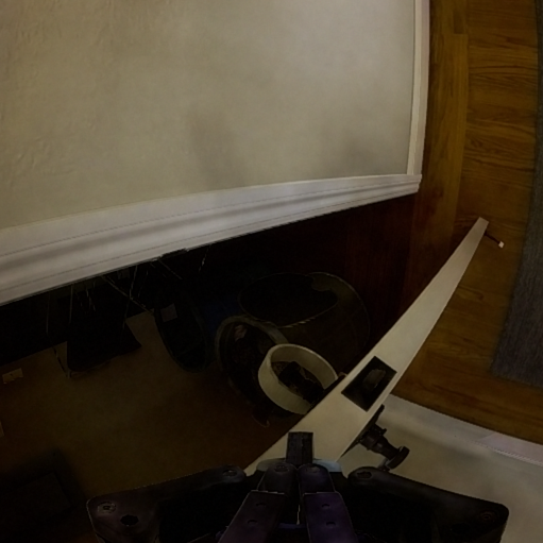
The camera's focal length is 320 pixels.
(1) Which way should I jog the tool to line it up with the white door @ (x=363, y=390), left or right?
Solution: right
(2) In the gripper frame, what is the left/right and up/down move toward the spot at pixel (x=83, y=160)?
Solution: 21.2 cm left; 19.8 cm up
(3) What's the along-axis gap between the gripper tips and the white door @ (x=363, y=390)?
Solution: about 8.3 cm
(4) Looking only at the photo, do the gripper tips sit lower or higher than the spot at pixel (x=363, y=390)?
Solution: lower
